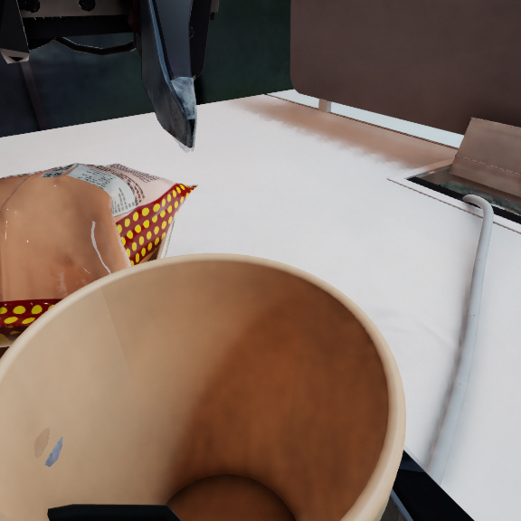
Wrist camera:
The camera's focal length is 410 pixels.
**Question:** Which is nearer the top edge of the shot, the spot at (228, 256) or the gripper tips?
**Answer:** the spot at (228, 256)

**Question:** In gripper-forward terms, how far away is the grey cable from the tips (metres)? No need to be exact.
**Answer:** 0.09 meters

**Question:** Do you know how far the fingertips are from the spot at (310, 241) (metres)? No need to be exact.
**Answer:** 0.28 meters

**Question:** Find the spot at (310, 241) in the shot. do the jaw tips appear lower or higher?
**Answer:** lower

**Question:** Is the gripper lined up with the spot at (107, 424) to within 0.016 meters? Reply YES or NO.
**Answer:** NO

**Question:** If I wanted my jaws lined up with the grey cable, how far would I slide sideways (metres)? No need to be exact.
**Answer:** 0.13 meters right

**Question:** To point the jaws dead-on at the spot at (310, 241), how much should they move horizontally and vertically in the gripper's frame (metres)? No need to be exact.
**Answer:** 0.08 meters right, 0.06 meters down

